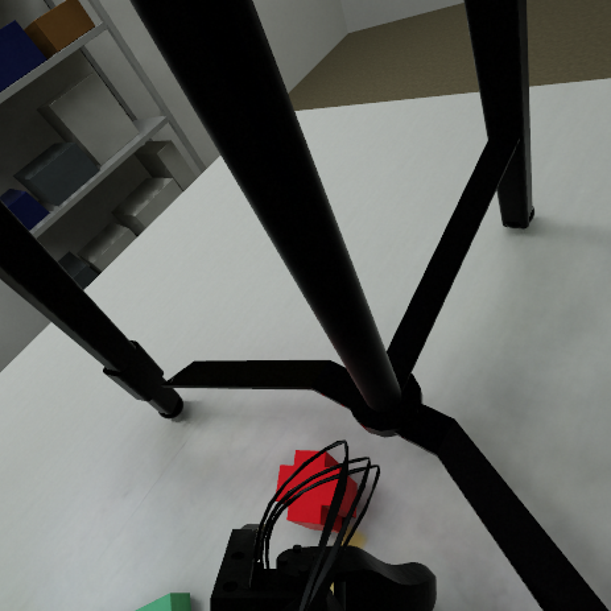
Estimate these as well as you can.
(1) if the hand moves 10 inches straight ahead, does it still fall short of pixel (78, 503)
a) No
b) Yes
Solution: a) No
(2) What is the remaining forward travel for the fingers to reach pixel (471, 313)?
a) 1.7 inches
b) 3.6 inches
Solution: b) 3.6 inches
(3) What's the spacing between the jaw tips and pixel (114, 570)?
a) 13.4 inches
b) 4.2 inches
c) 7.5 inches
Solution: c) 7.5 inches
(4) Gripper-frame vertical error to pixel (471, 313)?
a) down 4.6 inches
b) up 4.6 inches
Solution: b) up 4.6 inches
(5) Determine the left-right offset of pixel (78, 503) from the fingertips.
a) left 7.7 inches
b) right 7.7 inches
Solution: a) left 7.7 inches
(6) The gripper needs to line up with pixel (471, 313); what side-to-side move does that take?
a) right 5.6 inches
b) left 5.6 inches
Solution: a) right 5.6 inches
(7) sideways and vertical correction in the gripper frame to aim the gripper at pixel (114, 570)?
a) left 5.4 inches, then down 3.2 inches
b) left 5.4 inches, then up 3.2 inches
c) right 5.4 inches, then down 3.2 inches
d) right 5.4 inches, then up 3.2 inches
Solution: a) left 5.4 inches, then down 3.2 inches
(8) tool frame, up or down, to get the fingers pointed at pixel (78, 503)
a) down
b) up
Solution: a) down
